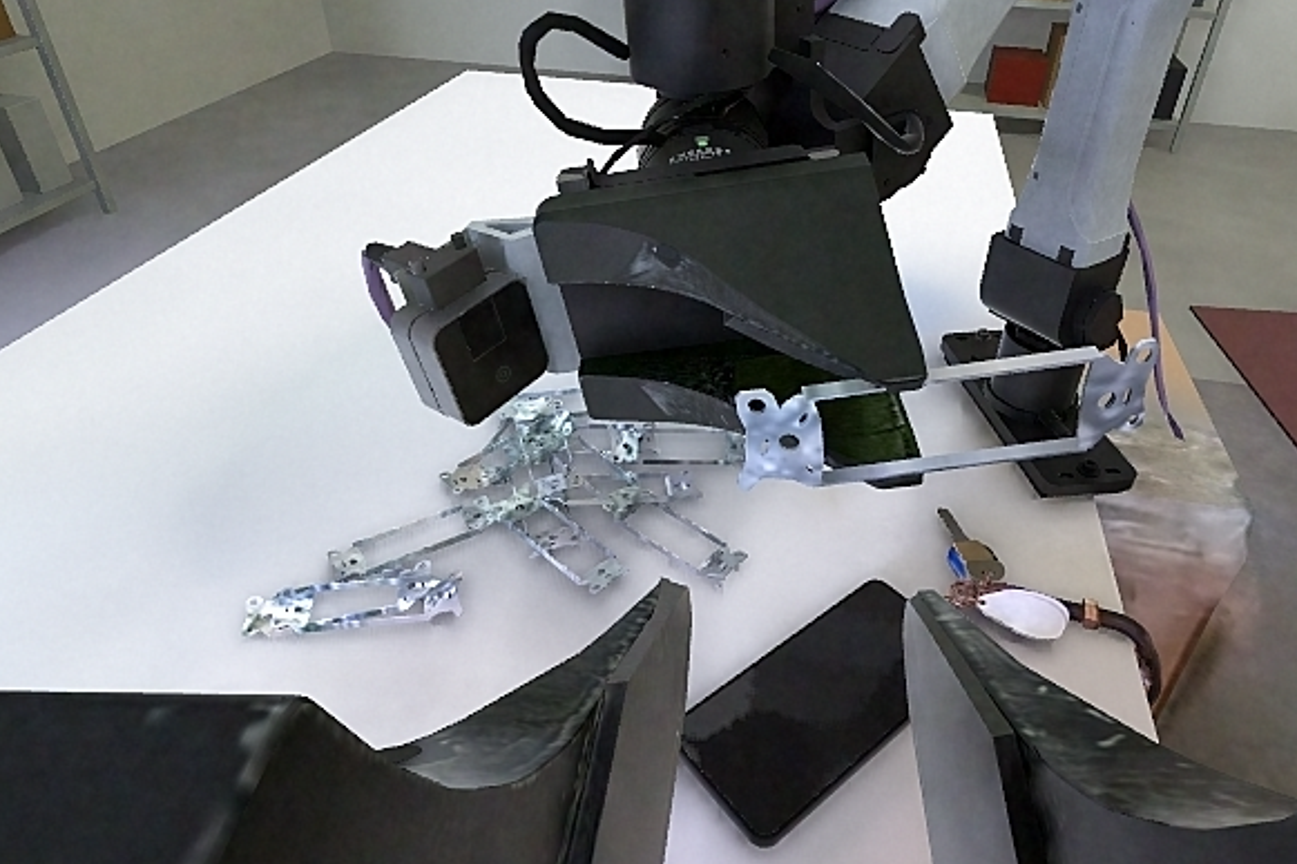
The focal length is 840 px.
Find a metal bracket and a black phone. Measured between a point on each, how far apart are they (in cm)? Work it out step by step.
Metal bracket: at (791, 463), depth ≈ 21.7 cm
Black phone: at (733, 742), depth ≈ 42.2 cm
Difference across the image ≈ 16.1 cm
Depth difference = 42.2 - 21.7 = 20.5 cm
Distance = √(difference across the image² + depth difference²) = √(16.1² + 20.5²) = 26.1 cm
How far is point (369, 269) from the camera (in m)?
0.307
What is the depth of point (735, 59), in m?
0.308
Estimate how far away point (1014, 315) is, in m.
0.588
